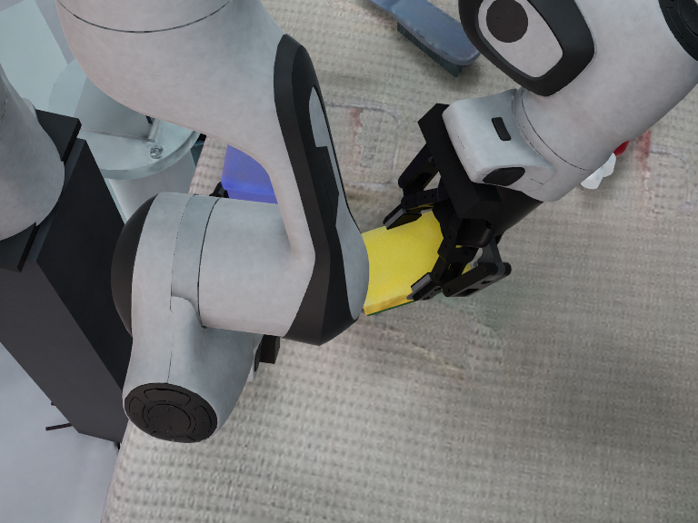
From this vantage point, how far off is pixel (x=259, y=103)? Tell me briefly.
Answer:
Estimated at 67.6 centimetres.
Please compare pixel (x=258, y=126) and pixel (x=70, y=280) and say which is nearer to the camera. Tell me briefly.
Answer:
Going with pixel (x=258, y=126).
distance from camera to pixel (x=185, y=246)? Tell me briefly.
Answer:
That's 80.7 centimetres.
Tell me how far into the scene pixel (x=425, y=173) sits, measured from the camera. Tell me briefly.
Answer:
Depth: 102.8 centimetres.
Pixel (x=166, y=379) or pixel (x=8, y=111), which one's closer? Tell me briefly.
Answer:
Pixel (x=166, y=379) is nearer the lens.
